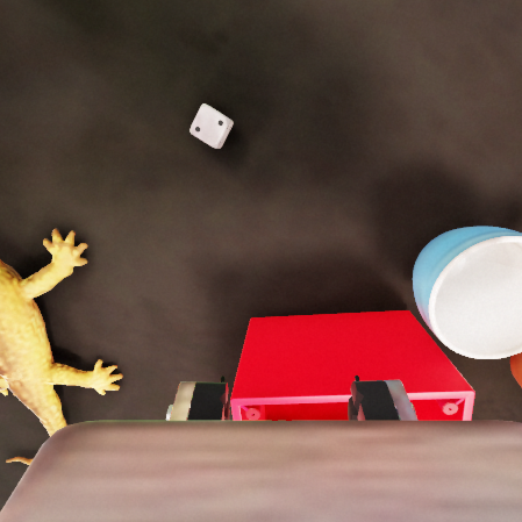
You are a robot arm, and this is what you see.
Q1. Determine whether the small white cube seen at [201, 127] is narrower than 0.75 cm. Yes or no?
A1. No

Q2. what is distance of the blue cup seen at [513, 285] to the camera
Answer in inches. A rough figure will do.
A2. 7 in

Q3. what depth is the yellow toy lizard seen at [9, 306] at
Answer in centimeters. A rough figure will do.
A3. 20 cm

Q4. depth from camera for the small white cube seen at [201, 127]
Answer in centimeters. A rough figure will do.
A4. 18 cm

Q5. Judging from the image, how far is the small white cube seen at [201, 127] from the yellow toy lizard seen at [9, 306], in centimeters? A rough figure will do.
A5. 15 cm

